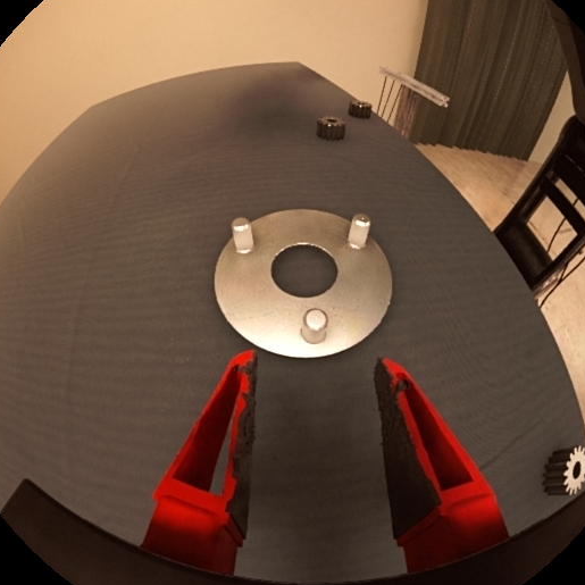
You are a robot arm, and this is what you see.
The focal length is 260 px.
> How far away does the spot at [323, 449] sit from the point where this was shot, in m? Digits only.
0.137
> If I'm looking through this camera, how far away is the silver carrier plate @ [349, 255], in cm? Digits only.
20.3
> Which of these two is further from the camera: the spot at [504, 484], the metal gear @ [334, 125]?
metal gear @ [334, 125]
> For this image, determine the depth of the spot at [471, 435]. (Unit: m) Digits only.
0.133
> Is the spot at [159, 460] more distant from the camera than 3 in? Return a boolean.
true
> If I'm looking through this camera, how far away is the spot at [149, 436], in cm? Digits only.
13.6
